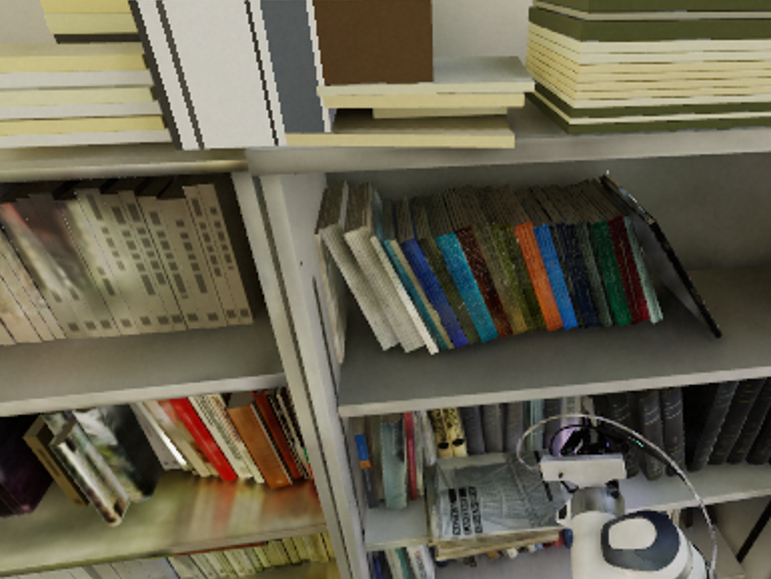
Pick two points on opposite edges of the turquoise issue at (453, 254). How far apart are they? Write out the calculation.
True span ≈ 26.7 cm
Edges: (430, 196), (488, 340)
Span in the image = sqrt((488 - 430)^2 + (340 - 196)^2) = 155 px
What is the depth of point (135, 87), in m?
0.434
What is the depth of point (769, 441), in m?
1.044
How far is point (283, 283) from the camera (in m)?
0.581
